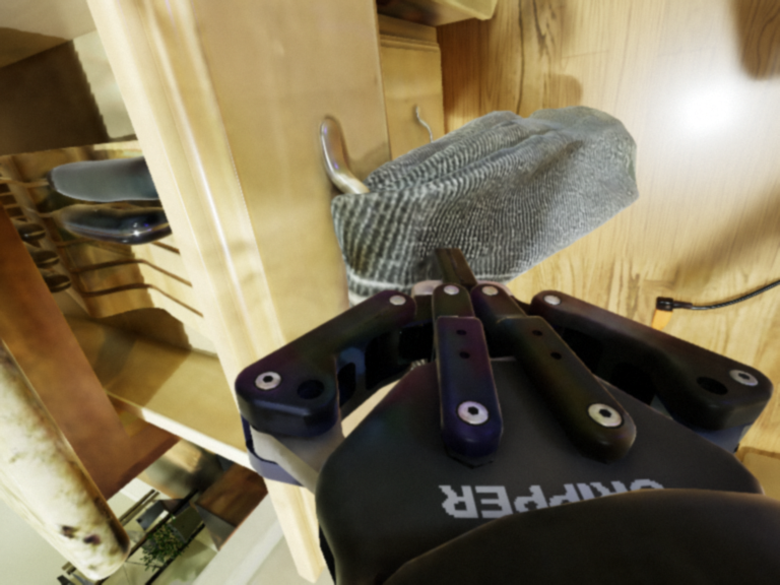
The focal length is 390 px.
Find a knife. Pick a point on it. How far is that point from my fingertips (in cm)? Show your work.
Where the fingertips would meet: at (444, 267), depth: about 17.2 cm
Knife: at (70, 176), depth: about 23.5 cm
Ahead = object depth - fingertip depth = 23.5 - 17.2 = 6.3 cm
Right of the fingertips: about -21.6 cm
Down from the fingertips: about -5.9 cm
Distance = sqrt(ahead^2 + right^2 + down^2) = sqrt(6.3^2 + (-21.6)^2 + (-5.9)^2) = 23.3 cm
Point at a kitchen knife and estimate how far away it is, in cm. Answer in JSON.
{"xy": [106, 221], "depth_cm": 21.8}
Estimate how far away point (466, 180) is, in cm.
18.7
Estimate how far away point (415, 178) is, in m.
0.184
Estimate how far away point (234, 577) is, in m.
1.384
